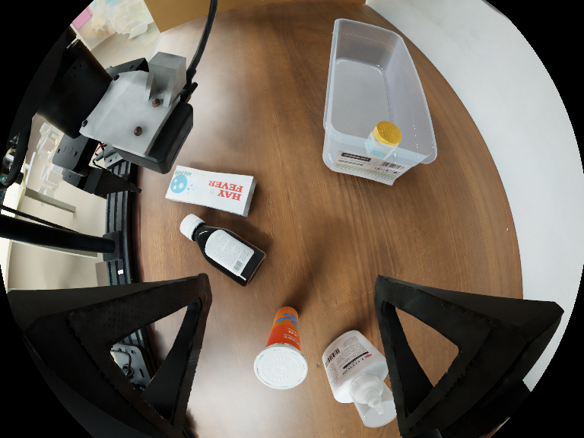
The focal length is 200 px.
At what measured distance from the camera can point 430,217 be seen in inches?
10.35

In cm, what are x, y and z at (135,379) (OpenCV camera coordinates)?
(-23.9, 24.5, 17.5)

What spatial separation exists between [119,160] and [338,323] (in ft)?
1.41

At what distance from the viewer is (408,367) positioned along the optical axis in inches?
2.14

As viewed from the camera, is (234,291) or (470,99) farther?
(470,99)

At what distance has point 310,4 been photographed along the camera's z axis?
42.6 centimetres

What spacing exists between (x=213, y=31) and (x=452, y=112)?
2.207ft

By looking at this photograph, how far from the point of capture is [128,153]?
0.09 m

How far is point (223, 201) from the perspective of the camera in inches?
9.56

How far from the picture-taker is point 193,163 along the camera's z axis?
28.3 cm

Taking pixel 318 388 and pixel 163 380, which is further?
pixel 318 388

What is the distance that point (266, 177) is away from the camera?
276 millimetres

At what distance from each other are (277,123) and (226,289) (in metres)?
0.26

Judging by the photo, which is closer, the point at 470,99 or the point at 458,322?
the point at 458,322

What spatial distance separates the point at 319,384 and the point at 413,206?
11.42 inches

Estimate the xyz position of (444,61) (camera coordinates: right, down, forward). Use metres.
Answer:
(0.404, -0.416, 0.313)

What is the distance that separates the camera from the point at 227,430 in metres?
0.19

